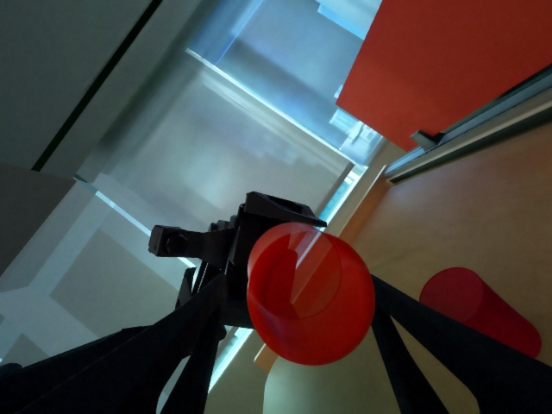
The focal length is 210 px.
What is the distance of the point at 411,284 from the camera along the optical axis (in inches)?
16.56

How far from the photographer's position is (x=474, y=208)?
1.315 feet

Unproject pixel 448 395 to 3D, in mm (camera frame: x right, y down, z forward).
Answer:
(211, 230, 251)

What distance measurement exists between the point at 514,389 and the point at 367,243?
0.746 m

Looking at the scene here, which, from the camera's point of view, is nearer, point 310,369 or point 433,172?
point 310,369

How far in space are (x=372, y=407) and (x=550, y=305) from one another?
278mm

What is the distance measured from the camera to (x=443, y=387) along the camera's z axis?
0.260 m

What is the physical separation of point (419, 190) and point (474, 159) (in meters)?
0.162

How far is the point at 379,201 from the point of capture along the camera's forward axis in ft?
2.918

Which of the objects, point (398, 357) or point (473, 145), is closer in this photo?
point (398, 357)

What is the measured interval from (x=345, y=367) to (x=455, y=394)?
9.25 inches

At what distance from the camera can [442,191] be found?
0.531 meters

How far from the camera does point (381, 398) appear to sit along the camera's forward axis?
32.4 cm

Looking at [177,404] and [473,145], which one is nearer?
[177,404]

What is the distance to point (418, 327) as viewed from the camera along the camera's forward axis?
70mm

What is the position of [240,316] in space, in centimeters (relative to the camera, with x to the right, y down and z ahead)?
(-2.9, 8.7, 16.4)

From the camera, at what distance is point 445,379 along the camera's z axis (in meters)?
0.265

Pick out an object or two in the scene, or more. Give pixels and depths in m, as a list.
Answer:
- red plastic cup (324,323): 0.085 m
